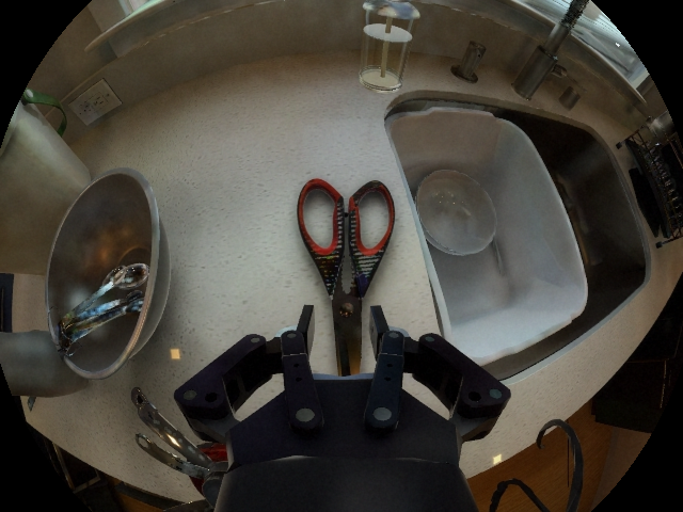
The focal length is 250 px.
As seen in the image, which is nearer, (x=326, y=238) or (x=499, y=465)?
(x=326, y=238)

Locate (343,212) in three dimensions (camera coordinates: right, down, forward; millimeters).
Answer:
(1, -39, 219)

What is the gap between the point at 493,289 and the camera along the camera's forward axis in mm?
444

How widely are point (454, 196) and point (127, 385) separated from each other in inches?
24.36

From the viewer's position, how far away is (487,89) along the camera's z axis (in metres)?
0.308

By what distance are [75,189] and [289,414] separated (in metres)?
0.390

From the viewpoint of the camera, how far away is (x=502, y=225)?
0.449 metres

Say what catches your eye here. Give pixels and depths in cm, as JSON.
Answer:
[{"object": "clear soap dispenser", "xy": [378, 50], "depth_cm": 21.7}, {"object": "measuring spoons", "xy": [123, 274], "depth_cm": 19.2}, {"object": "bowl", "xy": [440, 200], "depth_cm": 47.2}, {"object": "scissors", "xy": [360, 283], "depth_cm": 20.6}, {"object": "measuring cup", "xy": [174, 464], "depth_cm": 10.9}]

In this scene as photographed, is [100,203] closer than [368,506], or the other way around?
[368,506]

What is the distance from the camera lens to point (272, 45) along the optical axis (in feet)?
0.929

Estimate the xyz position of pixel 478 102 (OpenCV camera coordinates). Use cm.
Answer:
(23.3, -26.0, 31.7)

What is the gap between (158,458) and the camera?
0.106 m

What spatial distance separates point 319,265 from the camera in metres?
0.205

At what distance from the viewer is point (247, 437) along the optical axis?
2.44 inches

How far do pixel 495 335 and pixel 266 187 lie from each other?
355 millimetres

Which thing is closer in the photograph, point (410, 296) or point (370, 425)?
point (370, 425)

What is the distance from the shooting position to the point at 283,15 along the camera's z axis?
233 millimetres

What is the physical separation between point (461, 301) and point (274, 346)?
417 mm
